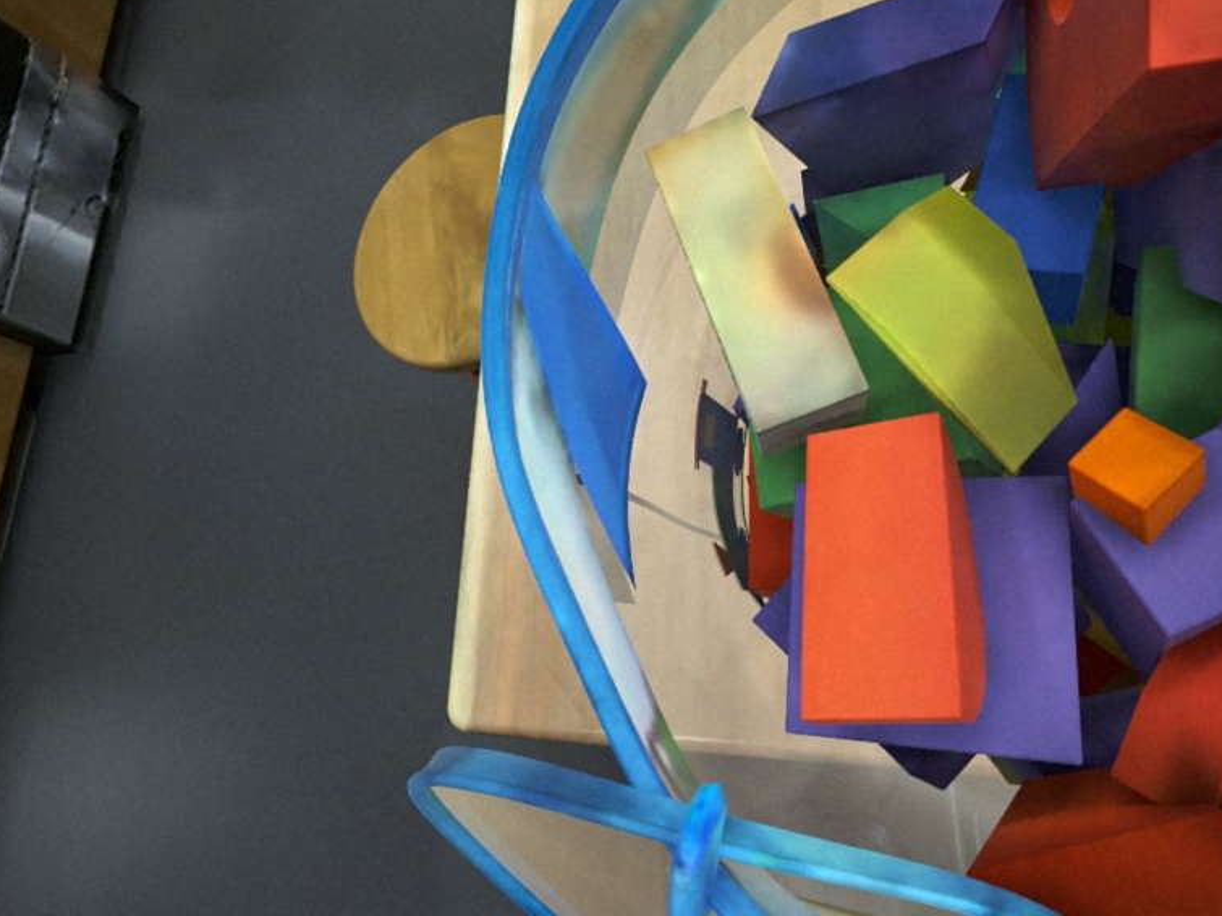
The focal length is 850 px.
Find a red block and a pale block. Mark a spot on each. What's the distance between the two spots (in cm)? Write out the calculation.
Red block: pixel (879, 502), depth ≈ 21.7 cm
Pale block: pixel (763, 293), depth ≈ 25.4 cm
Gap in the image plane ≈ 6.5 cm
Depth gap = 25.4 - 21.7 = 3.7 cm
Total distance = √(gap in the image plane² + depth gap²) = √(6.5² + 3.7²) = 7.5 cm
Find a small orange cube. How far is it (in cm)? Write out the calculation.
Position in the image: (1156, 473)
Edge pixels: (1107, 517), (1166, 428)
Size in the image = √((1166 - 1107)² + (517 - 428)²) = 107 px
Real size ≈ 2.4 cm
Depth = focal length · real size / size in the image = 850 · 2.4 / 107 = 19.1 cm
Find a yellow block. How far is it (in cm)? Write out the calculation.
Position in the image: (949, 251)
Edge pixels: (886, 224), (1064, 417)
Size in the image = √((1064 - 886)² + (417 - 224)²) = 263 px
Real size ≈ 6.8 cm
Depth = focal length · real size / size in the image = 850 · 6.8 / 263 = 22.0 cm
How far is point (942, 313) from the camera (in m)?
0.223
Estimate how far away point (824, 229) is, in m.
0.342
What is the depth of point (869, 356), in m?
0.286
